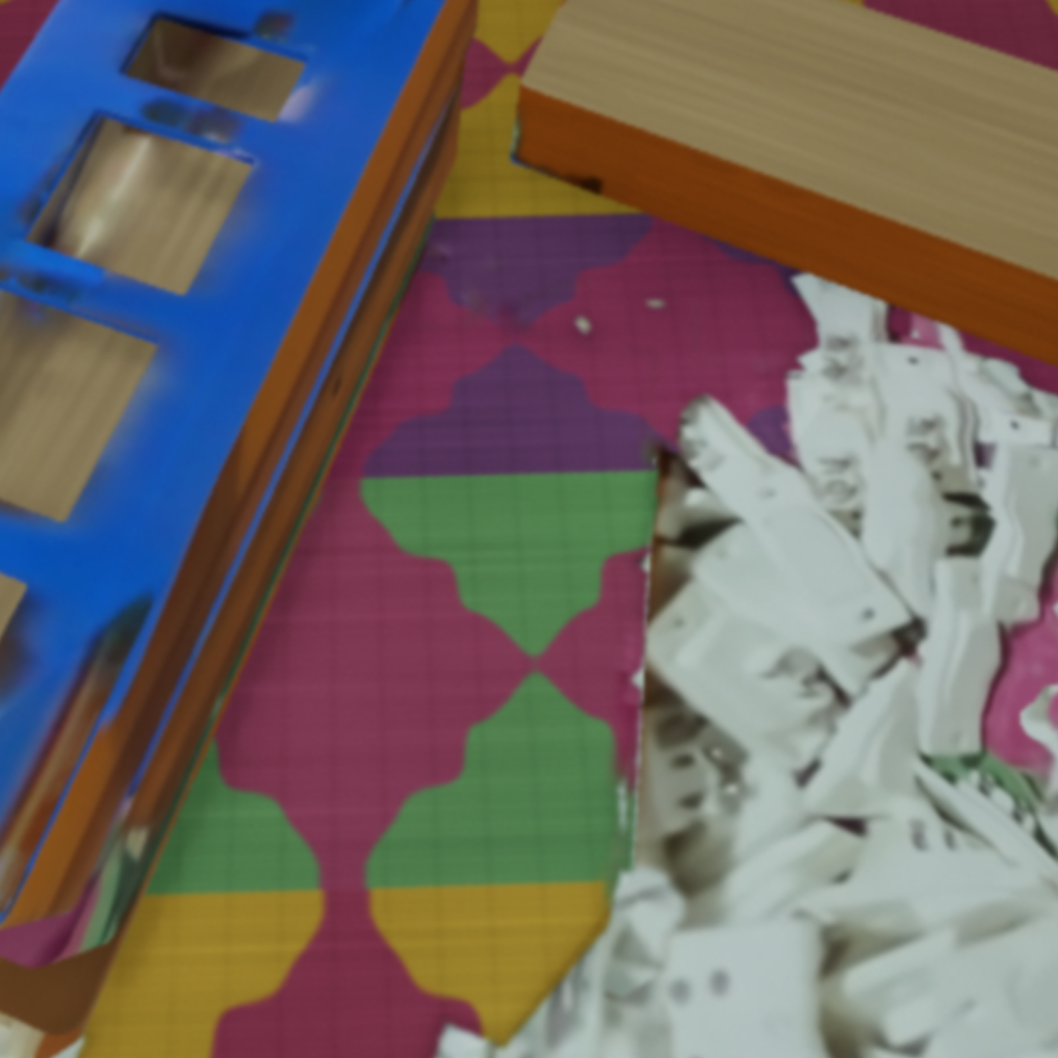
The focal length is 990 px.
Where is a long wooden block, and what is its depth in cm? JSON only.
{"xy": [1039, 220], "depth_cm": 29.9}
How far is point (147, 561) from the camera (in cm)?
17.4
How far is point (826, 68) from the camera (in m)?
0.319
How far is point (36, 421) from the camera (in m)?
0.221
